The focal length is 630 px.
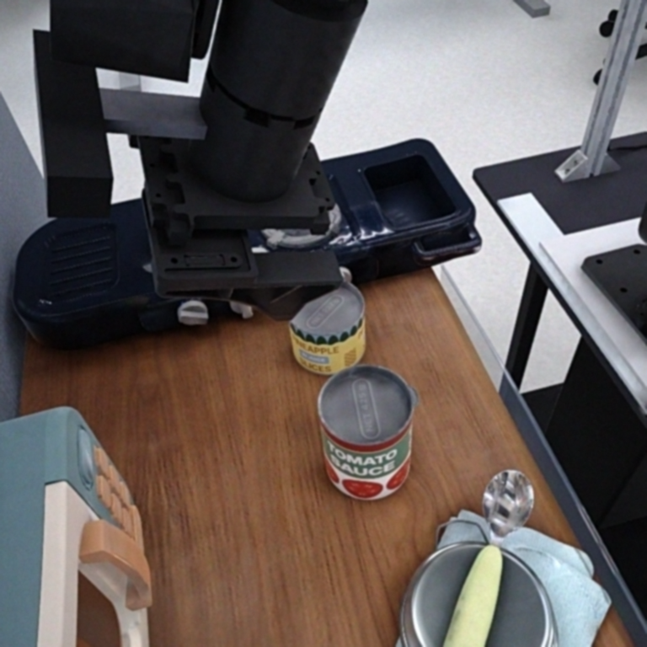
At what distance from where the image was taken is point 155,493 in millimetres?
491

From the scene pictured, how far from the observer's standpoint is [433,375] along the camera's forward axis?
54.5 cm

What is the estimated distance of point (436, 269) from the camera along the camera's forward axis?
1.587m

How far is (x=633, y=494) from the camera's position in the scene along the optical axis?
867mm

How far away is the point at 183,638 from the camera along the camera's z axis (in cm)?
42.0

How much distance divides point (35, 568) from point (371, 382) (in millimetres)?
241

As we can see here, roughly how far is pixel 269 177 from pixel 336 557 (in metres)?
0.280

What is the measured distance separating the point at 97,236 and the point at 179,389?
198mm

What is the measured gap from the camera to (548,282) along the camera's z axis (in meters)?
0.619

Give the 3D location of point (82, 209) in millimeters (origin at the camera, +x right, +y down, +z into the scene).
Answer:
(-102, -48, 266)

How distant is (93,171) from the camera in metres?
0.254

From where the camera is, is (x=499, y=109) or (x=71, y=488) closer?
(x=71, y=488)

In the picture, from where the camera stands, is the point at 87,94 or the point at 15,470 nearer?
the point at 87,94

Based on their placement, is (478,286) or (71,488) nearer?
(71,488)

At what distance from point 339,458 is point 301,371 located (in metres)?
0.134

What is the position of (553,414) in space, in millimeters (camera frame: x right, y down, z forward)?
(363, 143, 991)

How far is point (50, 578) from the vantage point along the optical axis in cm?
29.9

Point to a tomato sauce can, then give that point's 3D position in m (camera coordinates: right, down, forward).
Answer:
[378, 411], at (0.038, 0.061, 0.436)
